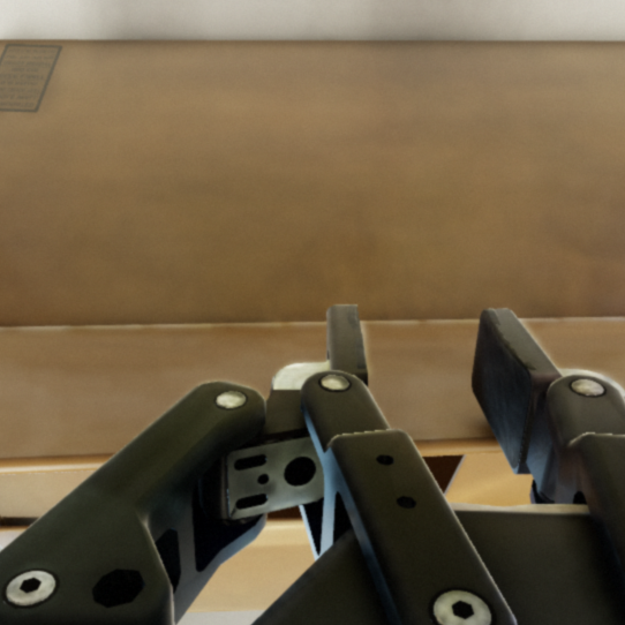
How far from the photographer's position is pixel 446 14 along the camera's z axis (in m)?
0.491

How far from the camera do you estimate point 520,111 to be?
446 millimetres

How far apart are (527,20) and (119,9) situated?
0.894 ft

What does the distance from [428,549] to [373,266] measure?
0.272 metres

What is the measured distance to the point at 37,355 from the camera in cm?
25.1

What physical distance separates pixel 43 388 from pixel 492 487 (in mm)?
319

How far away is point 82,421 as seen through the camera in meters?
0.171

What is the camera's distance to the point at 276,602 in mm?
83

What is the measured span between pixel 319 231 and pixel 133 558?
0.958 feet

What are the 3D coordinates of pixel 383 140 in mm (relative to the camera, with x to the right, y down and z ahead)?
(40, -99, 420)

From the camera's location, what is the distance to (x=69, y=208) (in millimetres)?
370

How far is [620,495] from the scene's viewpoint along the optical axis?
0.298 feet

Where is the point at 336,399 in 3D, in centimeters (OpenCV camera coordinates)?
(0.4, 1.5, 11.9)

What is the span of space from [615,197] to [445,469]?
14.06 inches

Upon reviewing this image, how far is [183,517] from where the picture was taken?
10.1 cm

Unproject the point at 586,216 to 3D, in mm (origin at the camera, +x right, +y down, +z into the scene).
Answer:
(141, -49, 379)

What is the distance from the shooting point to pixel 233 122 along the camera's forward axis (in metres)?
0.427
